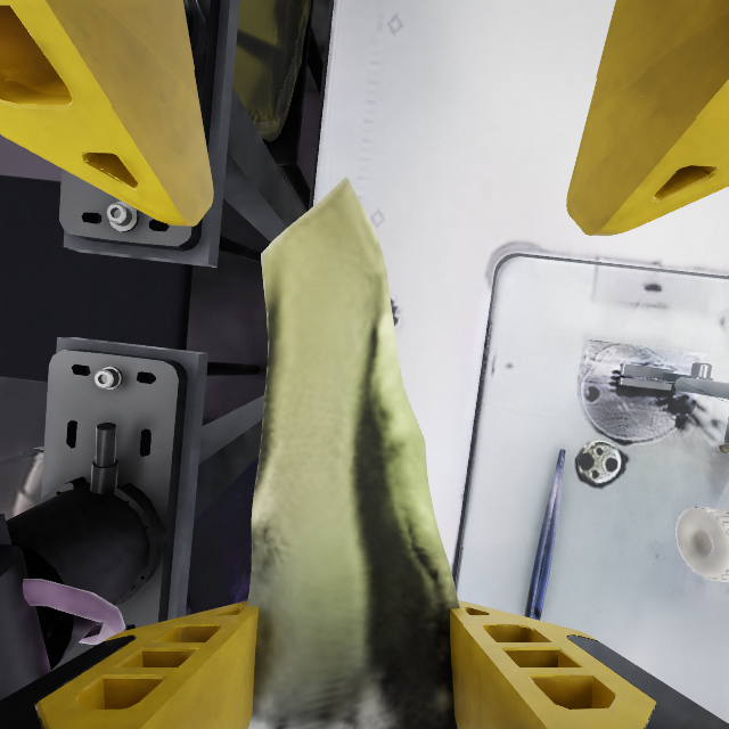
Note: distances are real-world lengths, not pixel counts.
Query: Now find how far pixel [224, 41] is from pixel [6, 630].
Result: ~0.260 meters
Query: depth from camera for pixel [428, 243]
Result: ~0.218 meters
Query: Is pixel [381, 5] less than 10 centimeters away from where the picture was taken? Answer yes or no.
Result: no
